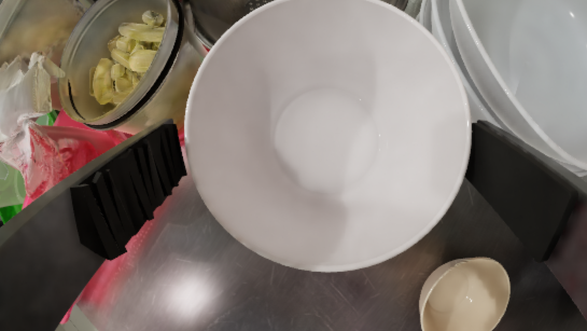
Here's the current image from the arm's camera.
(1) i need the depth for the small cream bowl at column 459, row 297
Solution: Roughly 225 mm from the viewpoint.
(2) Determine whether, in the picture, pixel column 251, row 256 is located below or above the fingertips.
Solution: In the picture, pixel column 251, row 256 is below the fingertips.
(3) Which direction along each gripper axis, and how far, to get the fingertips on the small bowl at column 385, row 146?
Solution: Using the gripper's own axes, the move from the fingertips to the small bowl at column 385, row 146 is 27 mm to the right, 12 mm down and 32 mm forward.
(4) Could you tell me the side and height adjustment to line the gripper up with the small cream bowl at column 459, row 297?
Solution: Shift it 138 mm to the right and 195 mm down.
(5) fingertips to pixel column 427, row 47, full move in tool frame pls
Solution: In the gripper's own frame, the offset from the fingertips to pixel column 427, row 47 is 36 mm to the right, 32 mm up and 15 mm forward.
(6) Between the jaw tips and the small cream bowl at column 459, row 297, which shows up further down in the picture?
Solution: In the picture, the small cream bowl at column 459, row 297 appears further down.
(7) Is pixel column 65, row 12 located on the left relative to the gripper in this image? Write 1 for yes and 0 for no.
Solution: 1
